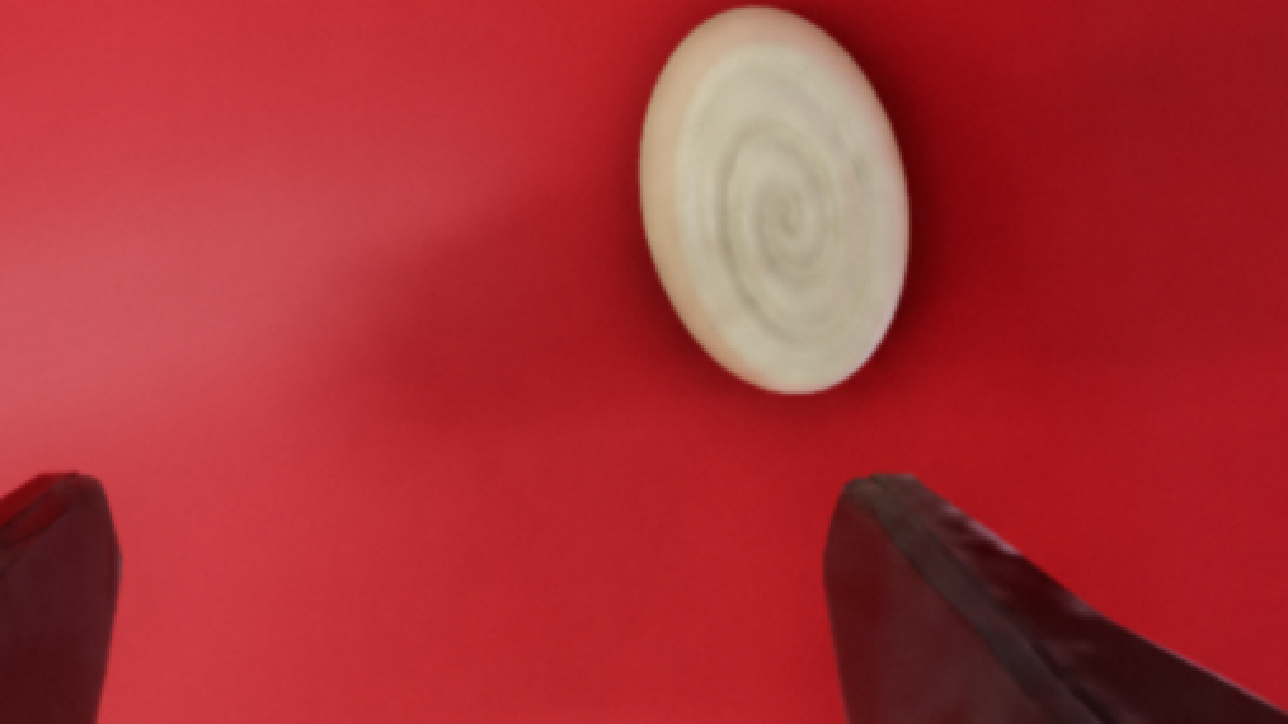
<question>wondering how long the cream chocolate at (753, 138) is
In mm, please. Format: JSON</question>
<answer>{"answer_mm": 38}</answer>
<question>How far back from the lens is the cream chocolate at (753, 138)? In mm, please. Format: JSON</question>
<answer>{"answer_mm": 170}</answer>
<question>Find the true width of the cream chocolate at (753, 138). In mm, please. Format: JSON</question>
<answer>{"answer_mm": 27}</answer>
